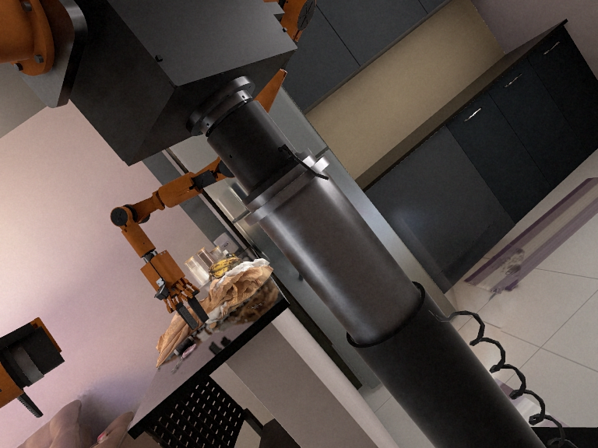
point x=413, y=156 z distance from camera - 2341 mm
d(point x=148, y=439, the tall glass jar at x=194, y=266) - 1298 mm
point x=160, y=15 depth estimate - 414 mm
